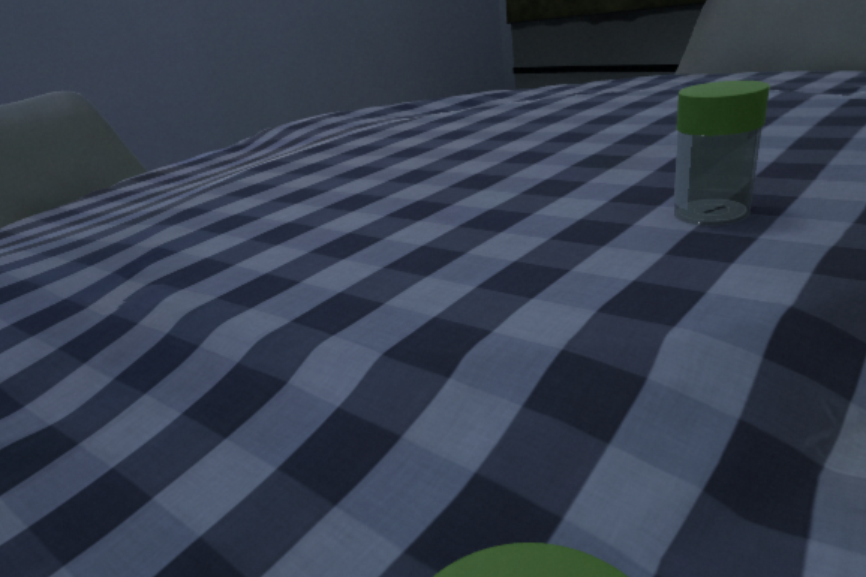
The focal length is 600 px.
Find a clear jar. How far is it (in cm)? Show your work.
Location: (727, 185)
Endpoints: (713, 225), (719, 135)
Size in the image = sqrt((719 - 713)**2 + (225 - 135)**2) = 90 px
True size ~ 5.5 cm
Distance from the camera = focal length * true size / size in the image = 600 * 5.5 / 90 = 36.7 cm
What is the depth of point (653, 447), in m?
0.240
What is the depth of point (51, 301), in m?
0.460
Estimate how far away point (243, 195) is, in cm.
60.8
